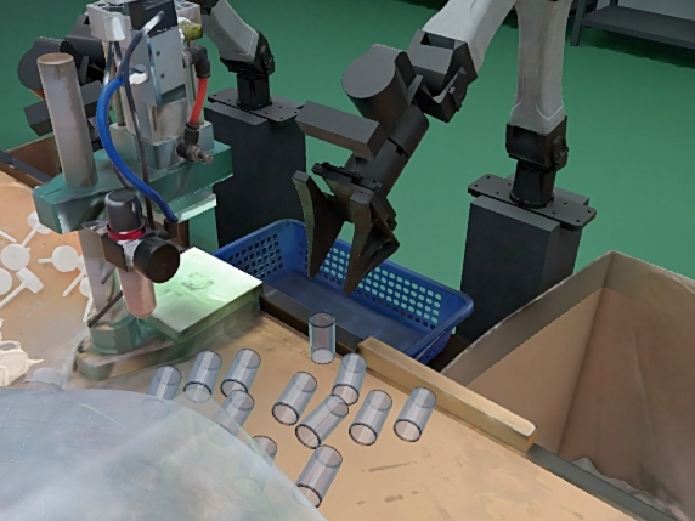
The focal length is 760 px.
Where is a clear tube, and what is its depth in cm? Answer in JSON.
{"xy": [321, 337], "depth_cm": 84.6}
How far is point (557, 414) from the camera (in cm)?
138.8
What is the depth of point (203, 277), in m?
0.928
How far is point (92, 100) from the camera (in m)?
0.864
